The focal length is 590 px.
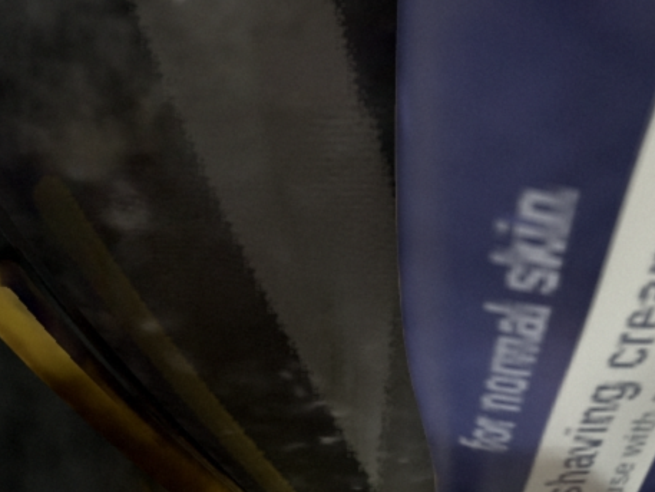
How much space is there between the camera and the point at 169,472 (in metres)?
0.108

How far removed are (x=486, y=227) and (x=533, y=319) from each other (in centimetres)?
1.0

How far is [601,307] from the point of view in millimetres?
42

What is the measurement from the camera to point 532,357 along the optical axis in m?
0.047

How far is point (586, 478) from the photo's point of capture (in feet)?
0.198

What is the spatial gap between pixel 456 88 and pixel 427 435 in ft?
0.137

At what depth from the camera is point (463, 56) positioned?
1.21 inches

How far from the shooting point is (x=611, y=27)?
2.7 centimetres

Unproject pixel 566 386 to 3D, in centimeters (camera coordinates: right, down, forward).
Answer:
(2.2, 1.3, 5.0)

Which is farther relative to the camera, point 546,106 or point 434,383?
point 434,383

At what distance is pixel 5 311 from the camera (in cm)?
7.6

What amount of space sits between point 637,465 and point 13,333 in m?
0.085

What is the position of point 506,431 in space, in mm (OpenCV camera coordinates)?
(18, 19, 56)

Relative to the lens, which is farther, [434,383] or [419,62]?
[434,383]

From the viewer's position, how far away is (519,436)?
0.184ft
